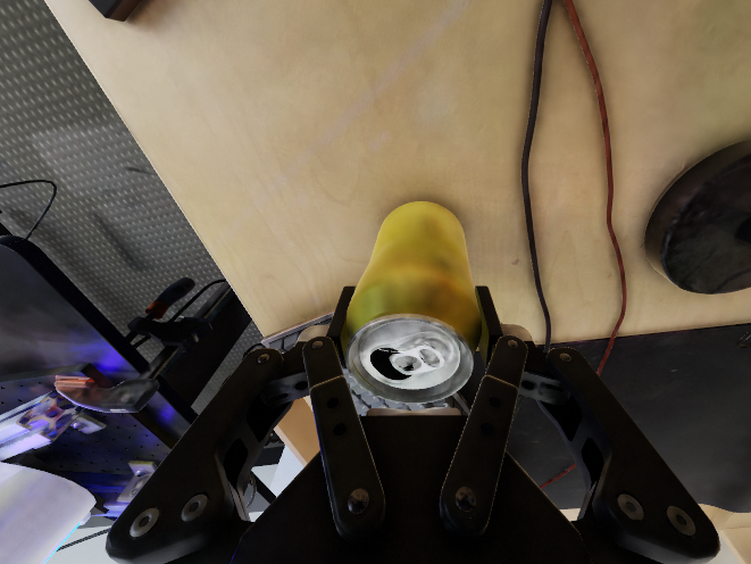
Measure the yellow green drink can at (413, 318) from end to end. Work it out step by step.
Actual size ≈ 12.2 cm
Opposite edges: (411, 403), (417, 201)
Apparent size = sqrt((417 - 411)^2 + (403 - 201)^2) = 202 px
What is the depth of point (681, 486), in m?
0.07
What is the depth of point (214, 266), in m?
1.15
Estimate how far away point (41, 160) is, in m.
0.94
